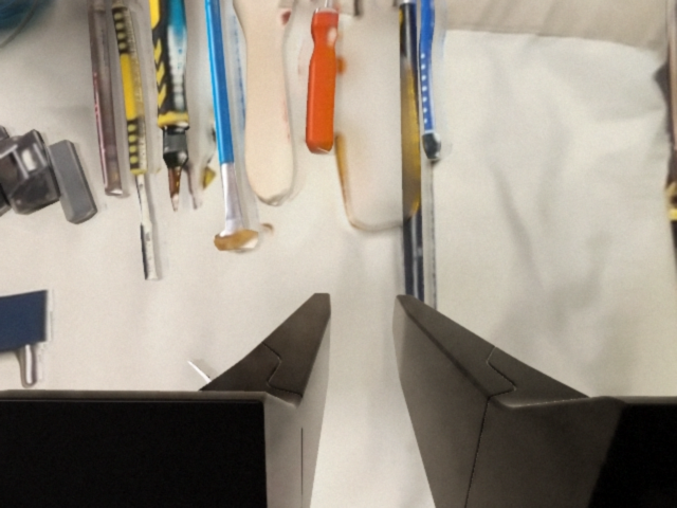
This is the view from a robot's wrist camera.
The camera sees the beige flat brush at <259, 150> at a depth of 0.191 m.
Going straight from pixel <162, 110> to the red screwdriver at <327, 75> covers 0.073 m.
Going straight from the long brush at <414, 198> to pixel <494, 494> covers 0.145 m.
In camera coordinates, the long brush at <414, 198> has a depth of 0.192 m.
